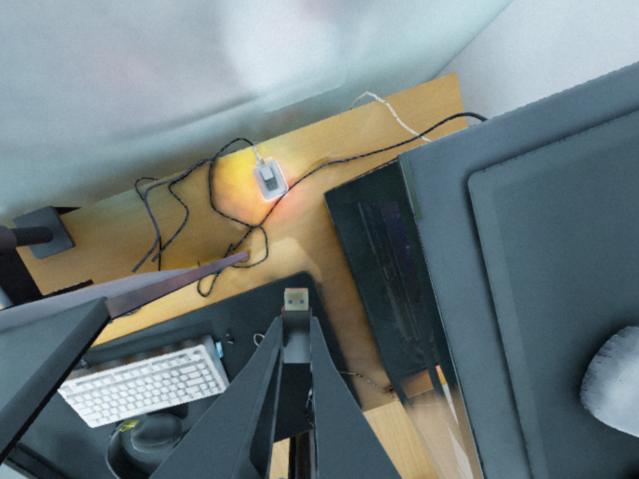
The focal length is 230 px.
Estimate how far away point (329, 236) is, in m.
0.49
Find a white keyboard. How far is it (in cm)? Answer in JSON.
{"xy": [152, 385], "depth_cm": 49.1}
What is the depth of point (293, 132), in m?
0.45
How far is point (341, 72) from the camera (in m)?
0.45
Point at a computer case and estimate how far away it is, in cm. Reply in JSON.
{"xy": [475, 147], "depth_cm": 11.0}
